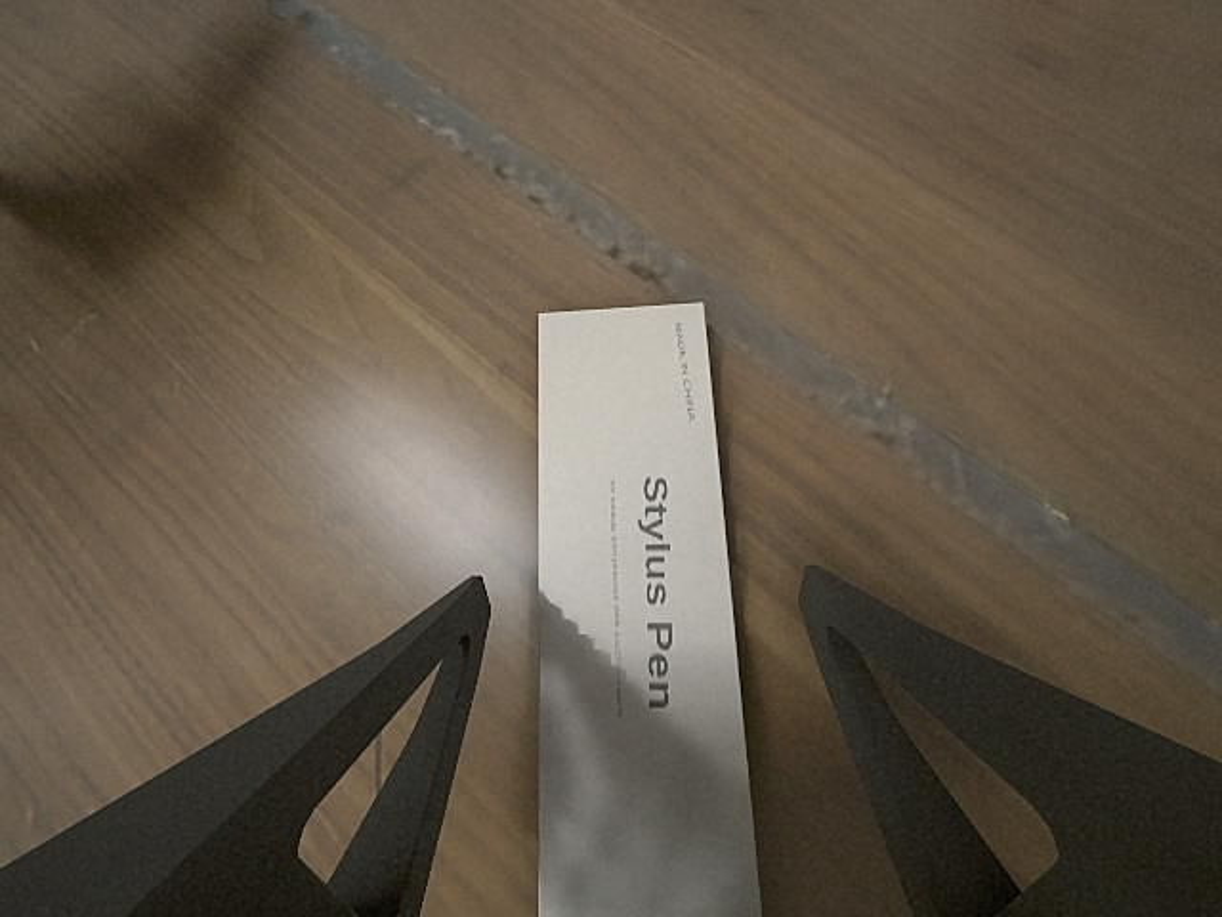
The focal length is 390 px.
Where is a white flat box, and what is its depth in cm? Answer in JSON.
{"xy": [617, 488], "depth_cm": 12.3}
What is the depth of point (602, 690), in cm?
11.2
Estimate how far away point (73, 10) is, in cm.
20.4
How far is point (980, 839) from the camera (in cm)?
6.9
